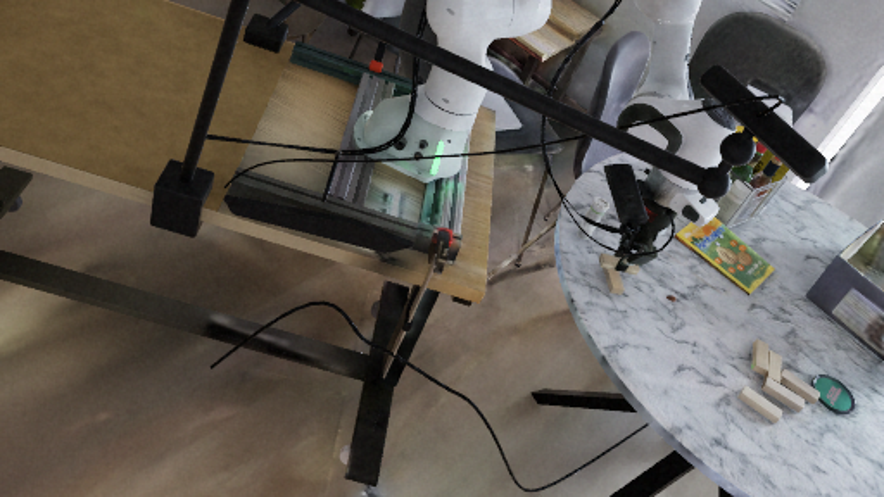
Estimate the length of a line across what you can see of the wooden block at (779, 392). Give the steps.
Real span ≈ 8.0 cm
Opposite edges: (763, 382), (803, 407)
Span in pixels = sqrt((803 - 763)^2 + (407 - 382)^2) = 47 px
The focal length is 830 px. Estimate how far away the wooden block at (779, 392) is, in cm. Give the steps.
Distance = focal length * real span / span in pixels = 830 * 8.0 / 47 = 141.3 cm
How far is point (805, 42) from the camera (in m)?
2.73
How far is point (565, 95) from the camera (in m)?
3.40
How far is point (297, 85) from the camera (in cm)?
174.4
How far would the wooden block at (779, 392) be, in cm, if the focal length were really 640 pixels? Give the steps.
Distance = focal length * real span / span in pixels = 640 * 8.0 / 47 = 108.9 cm
